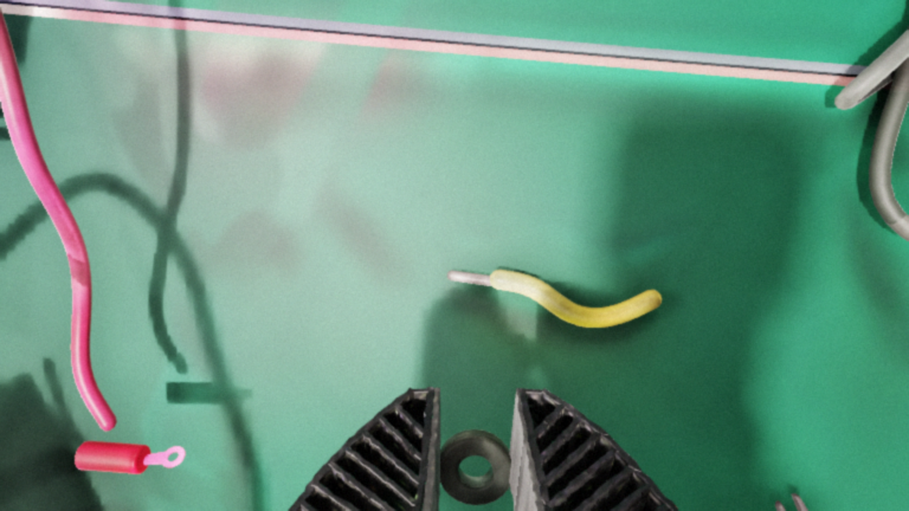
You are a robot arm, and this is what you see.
From the tips of the fingers, how far forward along the approach axis is the cable near column 882, row 187?
6.3 centimetres
Quick one: lateral offset from the jaws to the cable near column 882, row 187?
11.3 centimetres to the right
